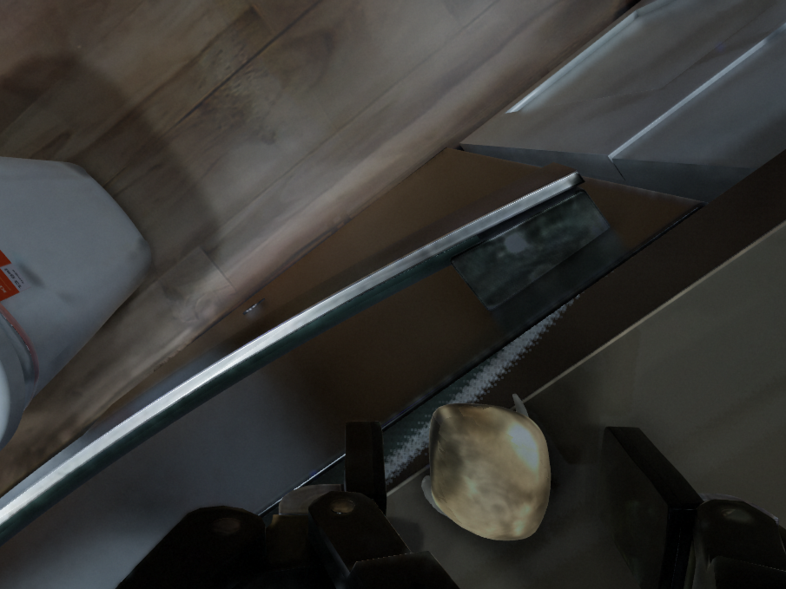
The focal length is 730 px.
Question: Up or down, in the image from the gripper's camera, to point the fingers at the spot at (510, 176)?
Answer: Up.

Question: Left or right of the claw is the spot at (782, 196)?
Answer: Right.

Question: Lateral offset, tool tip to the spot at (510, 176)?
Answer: Right by 67 mm.

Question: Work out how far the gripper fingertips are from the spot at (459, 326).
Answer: 118 mm.

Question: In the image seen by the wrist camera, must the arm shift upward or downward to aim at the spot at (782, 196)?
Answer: Up.

